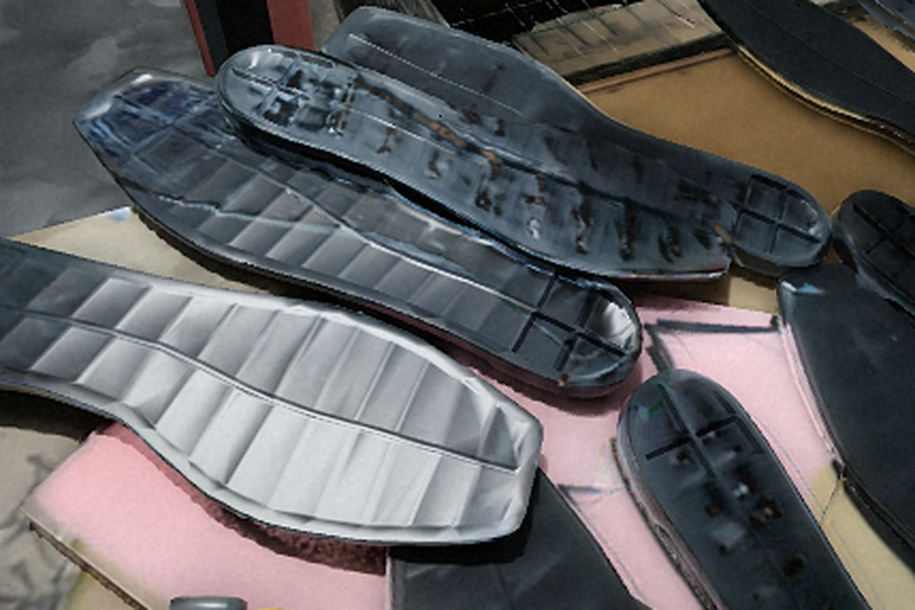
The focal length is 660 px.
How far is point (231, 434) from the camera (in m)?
0.21
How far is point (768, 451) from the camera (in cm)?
24.1
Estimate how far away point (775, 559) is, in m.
0.22
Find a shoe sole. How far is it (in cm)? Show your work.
Location: (103, 338)
Edges: (228, 509), (272, 294)
Span in the image = √((272 − 228)² + (509 − 294)²) = 219 px
Actual span ≈ 7.5 cm
Distance = focal length × actual span / span in the image = 660 × 7.5 / 219 = 22.6 cm
